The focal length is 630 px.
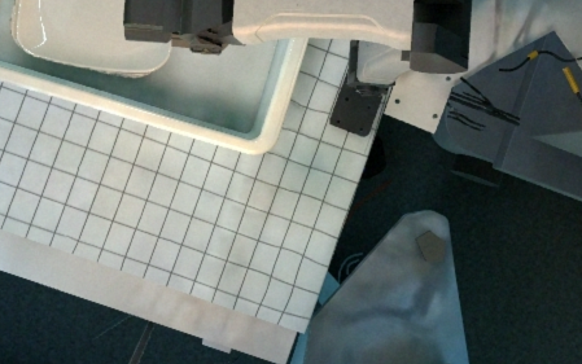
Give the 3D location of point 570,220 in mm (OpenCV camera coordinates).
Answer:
(832, 115, 1881)

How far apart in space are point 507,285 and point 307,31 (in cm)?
145.4

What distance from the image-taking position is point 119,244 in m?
1.03

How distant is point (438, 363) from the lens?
1218mm

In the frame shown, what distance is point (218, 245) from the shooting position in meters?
1.04

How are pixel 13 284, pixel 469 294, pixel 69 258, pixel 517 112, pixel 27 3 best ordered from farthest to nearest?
pixel 469 294
pixel 13 284
pixel 517 112
pixel 69 258
pixel 27 3

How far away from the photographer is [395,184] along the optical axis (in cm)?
183.1

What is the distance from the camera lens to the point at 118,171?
1028mm

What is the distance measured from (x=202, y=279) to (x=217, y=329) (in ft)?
0.29

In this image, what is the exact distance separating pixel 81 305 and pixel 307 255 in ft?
3.13

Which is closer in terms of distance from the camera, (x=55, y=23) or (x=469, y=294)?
(x=55, y=23)

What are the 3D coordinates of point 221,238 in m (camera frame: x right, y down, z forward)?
(-0.115, 0.093, 1.045)

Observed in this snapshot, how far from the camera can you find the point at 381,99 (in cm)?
104.9

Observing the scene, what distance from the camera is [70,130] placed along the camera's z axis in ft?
3.34

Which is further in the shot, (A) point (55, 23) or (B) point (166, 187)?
(B) point (166, 187)

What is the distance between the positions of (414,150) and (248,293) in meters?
0.93

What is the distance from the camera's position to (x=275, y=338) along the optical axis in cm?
106.1

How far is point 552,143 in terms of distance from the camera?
1581mm

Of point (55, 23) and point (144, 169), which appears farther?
point (144, 169)

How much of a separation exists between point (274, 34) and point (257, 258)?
49.4 cm

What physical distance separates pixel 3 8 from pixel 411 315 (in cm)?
89.5

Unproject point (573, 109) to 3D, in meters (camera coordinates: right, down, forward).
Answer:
(0.642, -0.165, 1.426)

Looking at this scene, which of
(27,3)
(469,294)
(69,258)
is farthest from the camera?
(469,294)
